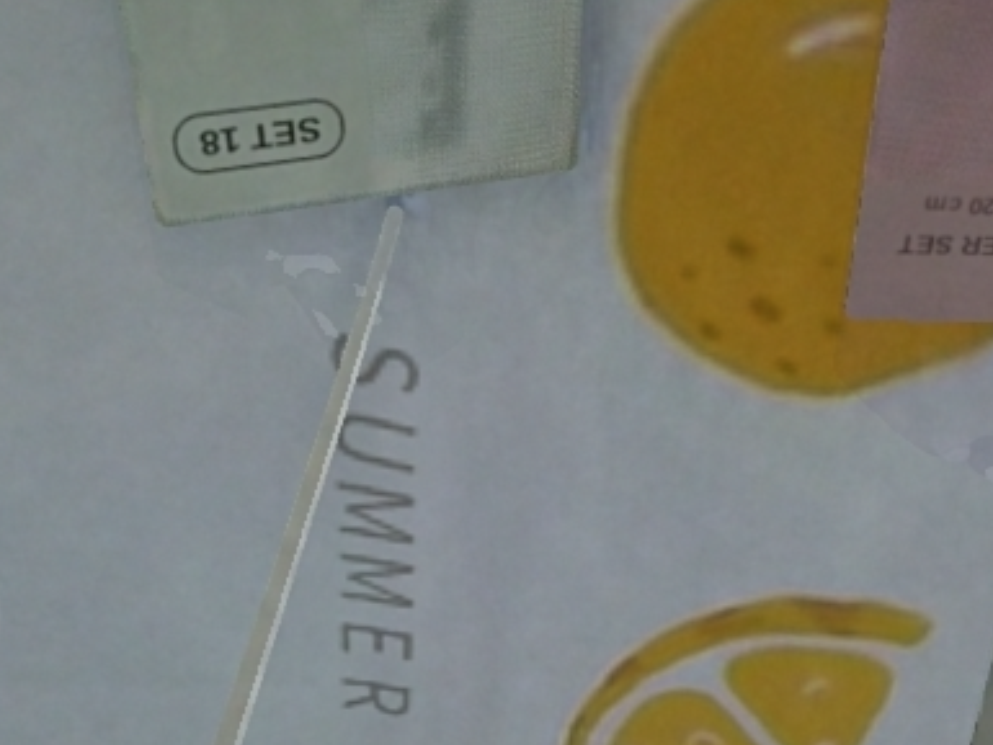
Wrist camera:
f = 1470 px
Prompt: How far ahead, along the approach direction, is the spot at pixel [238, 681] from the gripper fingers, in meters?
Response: roughly 0.05 meters

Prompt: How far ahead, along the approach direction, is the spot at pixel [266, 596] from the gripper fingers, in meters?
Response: roughly 0.07 meters

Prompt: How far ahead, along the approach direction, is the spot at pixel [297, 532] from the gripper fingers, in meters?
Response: roughly 0.09 meters

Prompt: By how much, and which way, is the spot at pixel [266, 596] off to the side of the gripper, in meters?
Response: 0.04 meters left

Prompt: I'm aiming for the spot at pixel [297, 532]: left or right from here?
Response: left

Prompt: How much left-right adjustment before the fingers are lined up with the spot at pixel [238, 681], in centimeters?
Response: 4 centimeters left

